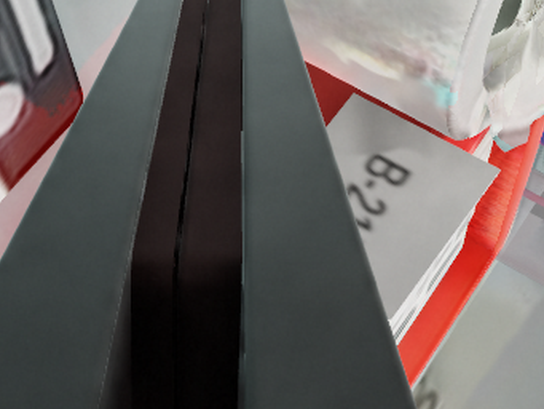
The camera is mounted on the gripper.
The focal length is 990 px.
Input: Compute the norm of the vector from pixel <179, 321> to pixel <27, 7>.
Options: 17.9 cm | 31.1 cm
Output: 17.9 cm
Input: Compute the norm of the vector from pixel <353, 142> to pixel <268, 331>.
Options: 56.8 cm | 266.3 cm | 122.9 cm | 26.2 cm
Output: 26.2 cm
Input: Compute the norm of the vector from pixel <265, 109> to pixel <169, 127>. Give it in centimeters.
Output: 0.6 cm
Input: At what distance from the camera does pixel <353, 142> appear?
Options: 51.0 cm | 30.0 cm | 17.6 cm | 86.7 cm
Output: 30.0 cm
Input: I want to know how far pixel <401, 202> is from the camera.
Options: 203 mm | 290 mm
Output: 290 mm
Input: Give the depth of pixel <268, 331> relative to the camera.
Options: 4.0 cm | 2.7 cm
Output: 4.0 cm
